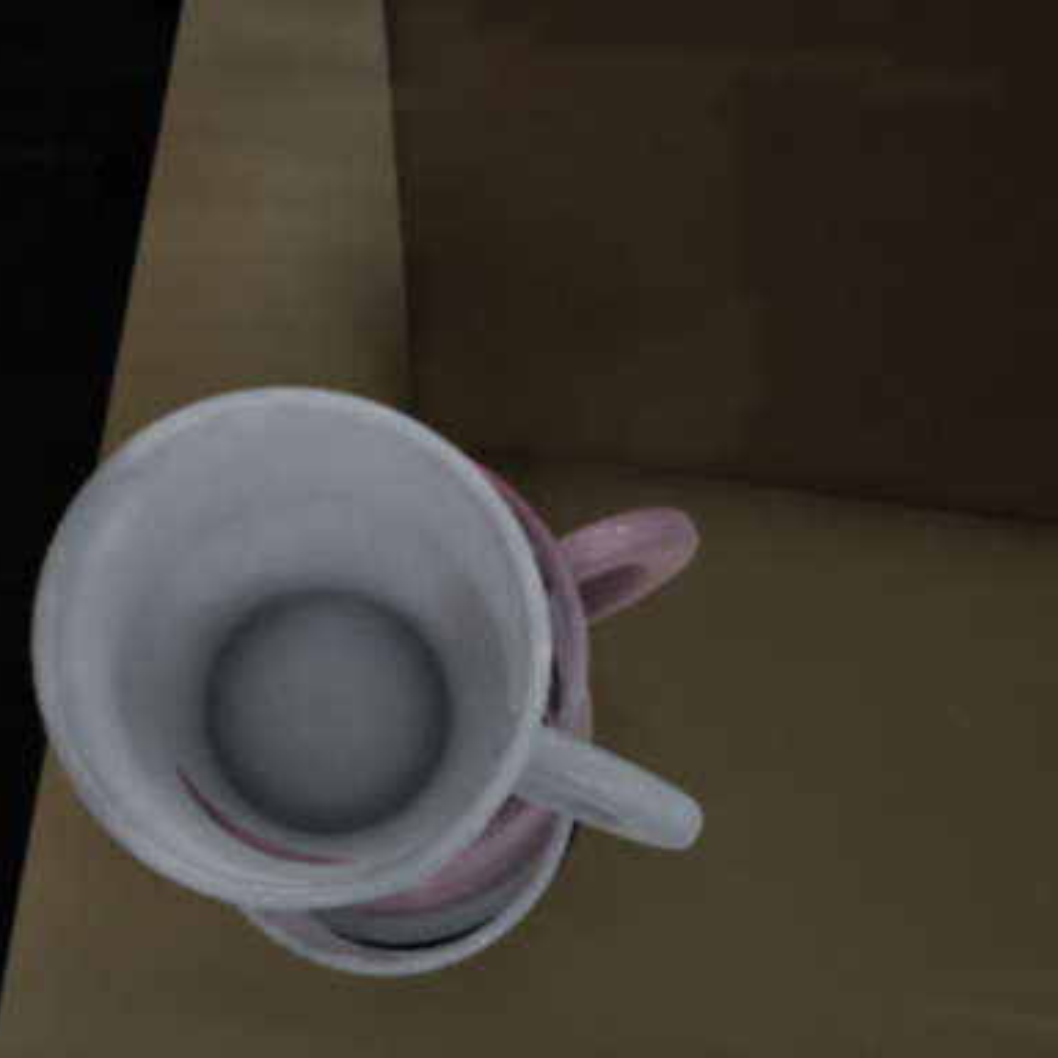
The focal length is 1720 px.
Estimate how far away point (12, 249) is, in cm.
144.9
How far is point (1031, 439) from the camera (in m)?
0.414
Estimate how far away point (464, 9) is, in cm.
28.1
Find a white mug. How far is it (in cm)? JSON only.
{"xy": [362, 646], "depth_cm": 26.7}
